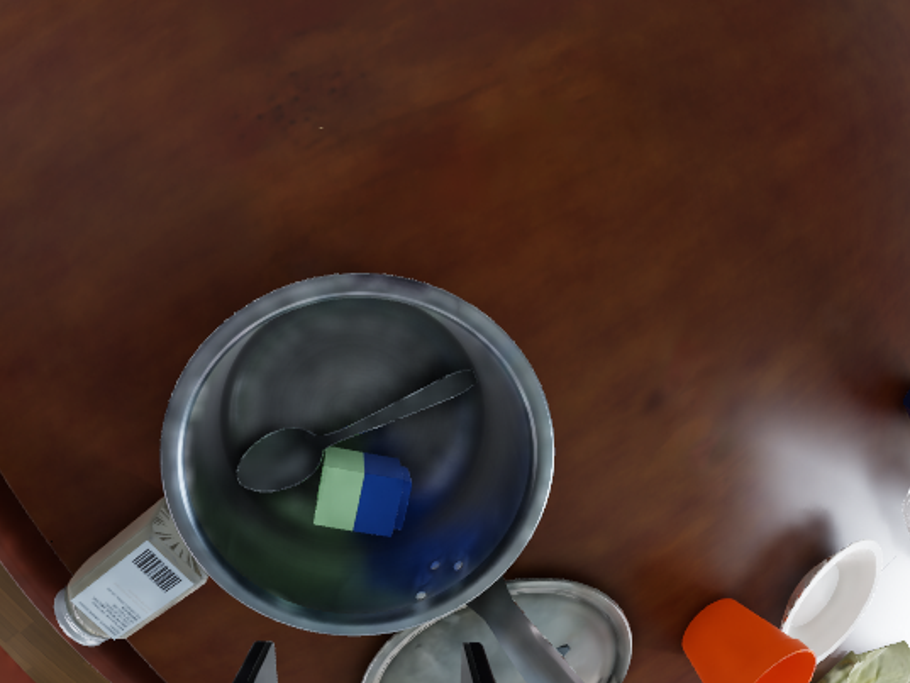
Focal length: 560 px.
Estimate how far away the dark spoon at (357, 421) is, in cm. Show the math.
True span ≈ 12.4 cm
Edges: (239, 481), (459, 371)
Span in pixels = √((459 − 239)² + (481 − 371)²) = 246 px
Distance from the camera = focal length × true span / span in pixels = 560 × 12.4 / 246 = 28.2 cm
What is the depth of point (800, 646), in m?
0.26
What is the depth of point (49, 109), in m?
0.25
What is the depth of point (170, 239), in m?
0.27
